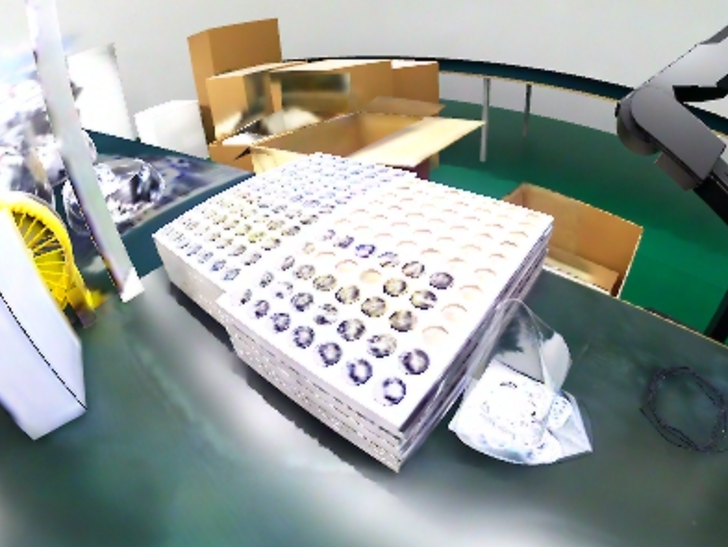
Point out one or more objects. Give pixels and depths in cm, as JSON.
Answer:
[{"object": "white upright carton", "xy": [47, 388], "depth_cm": 35.6}]

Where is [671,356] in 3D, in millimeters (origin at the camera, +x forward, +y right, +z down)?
(392, 419, 114)

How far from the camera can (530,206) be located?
120.7 cm

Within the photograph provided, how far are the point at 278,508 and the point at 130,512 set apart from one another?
17.4 centimetres

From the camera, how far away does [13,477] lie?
0.31 meters

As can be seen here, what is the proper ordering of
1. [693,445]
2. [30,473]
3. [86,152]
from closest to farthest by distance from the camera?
[693,445], [30,473], [86,152]

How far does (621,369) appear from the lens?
395 mm

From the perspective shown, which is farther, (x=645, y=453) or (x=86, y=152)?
(x=86, y=152)

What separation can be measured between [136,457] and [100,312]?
1.118 ft

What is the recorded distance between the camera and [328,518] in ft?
1.00

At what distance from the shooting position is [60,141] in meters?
0.42

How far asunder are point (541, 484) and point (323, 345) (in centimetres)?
25.5

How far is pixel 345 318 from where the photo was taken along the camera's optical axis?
0.38 meters

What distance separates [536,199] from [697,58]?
2.680 feet

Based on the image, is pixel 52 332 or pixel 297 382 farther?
pixel 52 332

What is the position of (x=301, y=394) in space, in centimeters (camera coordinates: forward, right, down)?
(38.9, -6.8, 12.8)

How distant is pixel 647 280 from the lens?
5.236 feet

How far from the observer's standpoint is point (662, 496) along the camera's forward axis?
255 millimetres
